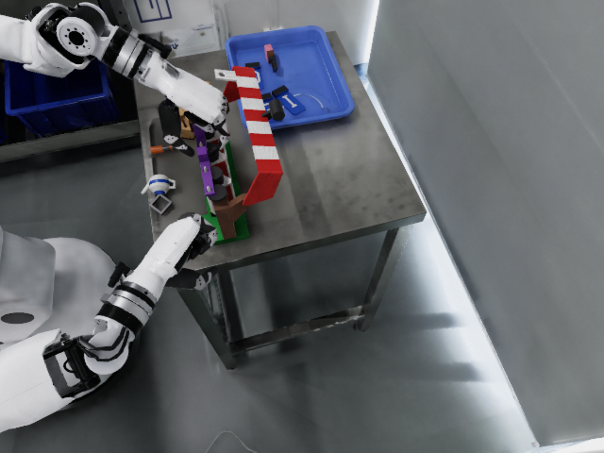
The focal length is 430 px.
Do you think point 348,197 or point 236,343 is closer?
point 348,197

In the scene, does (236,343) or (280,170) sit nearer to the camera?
(280,170)

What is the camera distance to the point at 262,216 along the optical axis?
0.87 metres

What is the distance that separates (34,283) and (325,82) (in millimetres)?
871

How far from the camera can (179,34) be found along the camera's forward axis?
5.625ft

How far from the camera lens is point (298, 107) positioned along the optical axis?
101.1 cm

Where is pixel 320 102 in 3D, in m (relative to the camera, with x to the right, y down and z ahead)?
(0.044, -0.293, 1.026)

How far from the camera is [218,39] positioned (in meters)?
1.77

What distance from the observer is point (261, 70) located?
108.2 cm

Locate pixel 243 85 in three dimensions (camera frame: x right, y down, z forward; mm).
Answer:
(-104, -250, 774)

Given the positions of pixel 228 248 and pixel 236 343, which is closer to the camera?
pixel 228 248

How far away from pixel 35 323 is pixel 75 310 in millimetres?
119

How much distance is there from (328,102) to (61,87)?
4.402 ft

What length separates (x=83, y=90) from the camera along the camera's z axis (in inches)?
71.29

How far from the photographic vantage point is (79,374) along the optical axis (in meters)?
0.53

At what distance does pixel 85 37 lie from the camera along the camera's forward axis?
604mm

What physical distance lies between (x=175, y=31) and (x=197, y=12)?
11.5 cm

